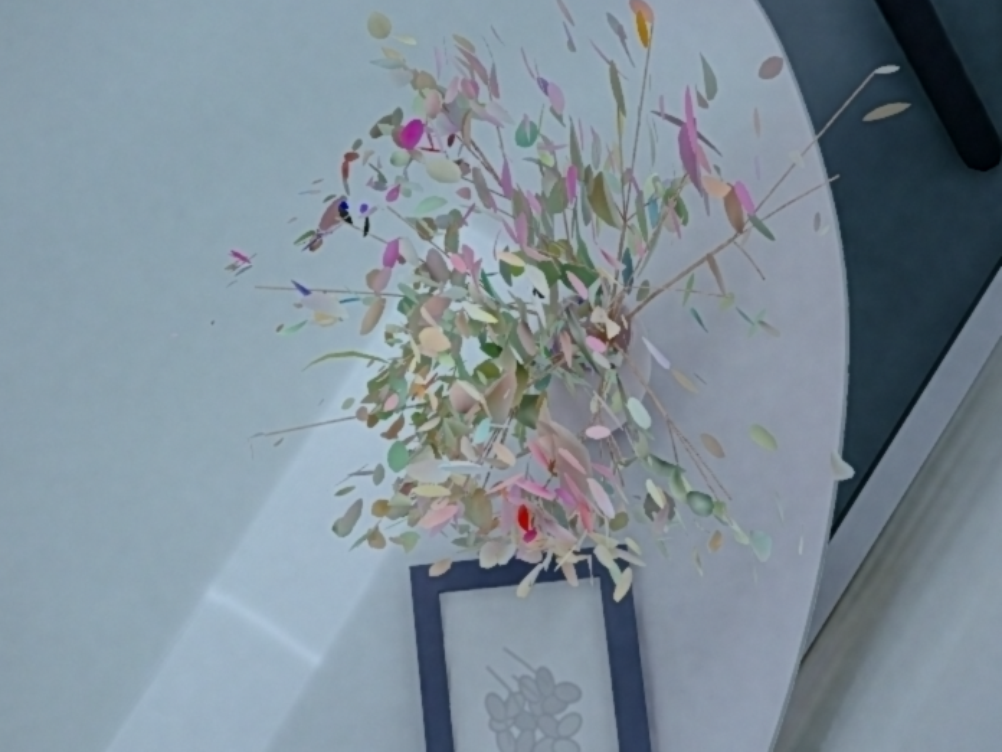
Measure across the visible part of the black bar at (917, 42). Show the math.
Real span ≈ 4.1 cm
Edges: (901, 51), (944, 28)
Apparent span = sqrt((944 - 901)^2 + (51 - 28)^2) = 49 px
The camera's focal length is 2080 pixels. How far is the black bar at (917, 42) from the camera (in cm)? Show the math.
Depth = focal length * real span / apparent span = 2080 * 4.1 / 49 = 174.0 cm
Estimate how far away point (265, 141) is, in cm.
116.0
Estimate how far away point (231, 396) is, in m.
1.125
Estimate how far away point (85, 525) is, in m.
1.111
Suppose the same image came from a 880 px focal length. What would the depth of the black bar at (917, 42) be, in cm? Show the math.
Depth = focal length * real span / apparent span = 880 * 4.1 / 49 = 73.6 cm
